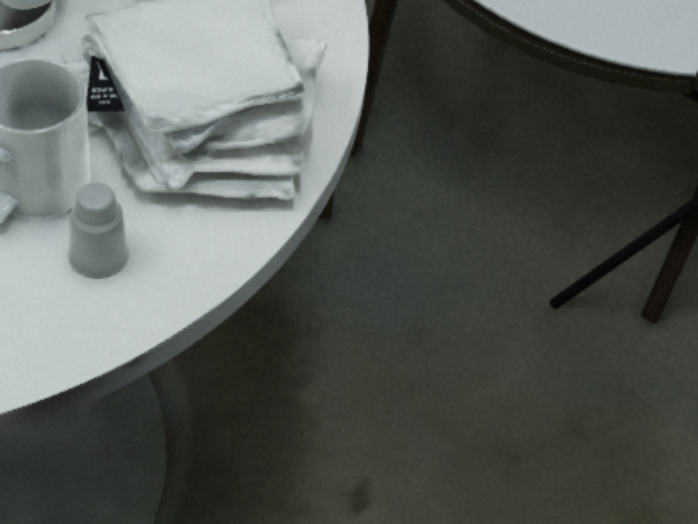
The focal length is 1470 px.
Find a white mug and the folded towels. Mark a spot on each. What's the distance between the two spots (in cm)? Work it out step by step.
White mug: pixel (47, 148), depth: about 109.5 cm
Folded towels: pixel (203, 32), depth: about 119.9 cm
Offset across the image: about 15.1 cm
Depth offset = 119.9 - 109.5 = 10.4 cm
Total distance = sqrt(offset across the image^2 + depth offset^2) = sqrt(15.1^2 + 10.4^2) = 18.3 cm
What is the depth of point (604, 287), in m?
2.054
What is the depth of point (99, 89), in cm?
119.2
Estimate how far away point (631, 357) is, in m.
1.977
